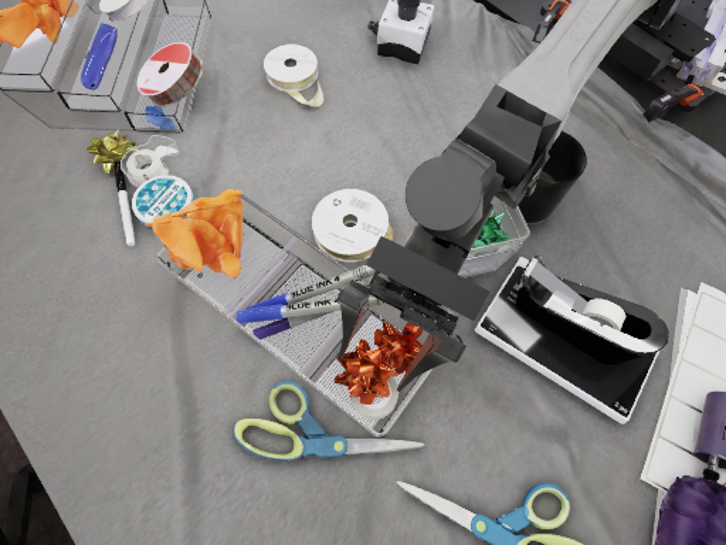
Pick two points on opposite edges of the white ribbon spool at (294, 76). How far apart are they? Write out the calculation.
Physical size ≈ 7.9 cm
Edges: (268, 81), (317, 72)
Apparent size = √((317 - 268)² + (81 - 72)²) = 50 px
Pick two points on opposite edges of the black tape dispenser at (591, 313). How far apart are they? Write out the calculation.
Physical size ≈ 7.0 cm
Edges: (575, 347), (602, 292)
Apparent size = √((602 - 575)² + (347 - 292)²) = 61 px
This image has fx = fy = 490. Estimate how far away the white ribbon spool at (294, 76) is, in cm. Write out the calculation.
Distance = focal length · physical size / apparent size = 490 · 7.9 / 50 = 77.4 cm
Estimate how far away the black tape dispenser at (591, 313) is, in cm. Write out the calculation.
Distance = focal length · physical size / apparent size = 490 · 7.0 / 61 = 56.2 cm
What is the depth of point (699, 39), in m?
0.74
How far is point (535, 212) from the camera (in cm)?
62.2
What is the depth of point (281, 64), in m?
0.75
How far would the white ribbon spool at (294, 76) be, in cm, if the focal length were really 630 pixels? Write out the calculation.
Distance = focal length · physical size / apparent size = 630 · 7.9 / 50 = 99.5 cm
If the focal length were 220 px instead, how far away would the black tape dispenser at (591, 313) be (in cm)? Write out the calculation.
Distance = focal length · physical size / apparent size = 220 · 7.0 / 61 = 25.2 cm
